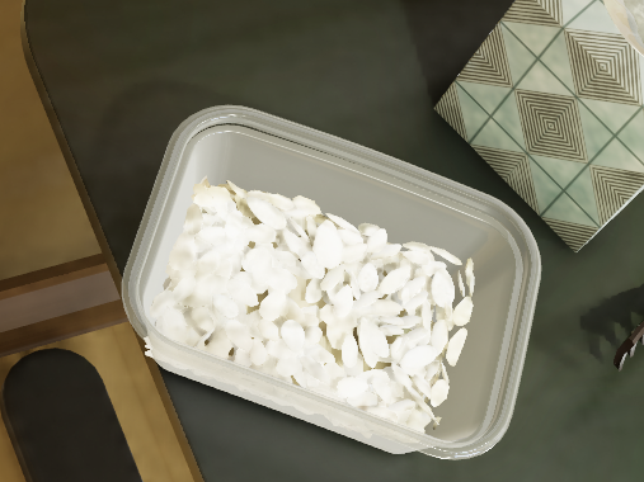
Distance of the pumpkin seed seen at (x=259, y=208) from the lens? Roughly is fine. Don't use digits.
one hundred fourteen centimetres
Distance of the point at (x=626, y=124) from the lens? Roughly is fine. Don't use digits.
one hundred thirteen centimetres
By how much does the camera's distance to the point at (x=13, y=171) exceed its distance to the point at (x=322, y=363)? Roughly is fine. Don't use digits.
forty-six centimetres
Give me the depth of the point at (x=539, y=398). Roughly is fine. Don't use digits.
one hundred eighteen centimetres
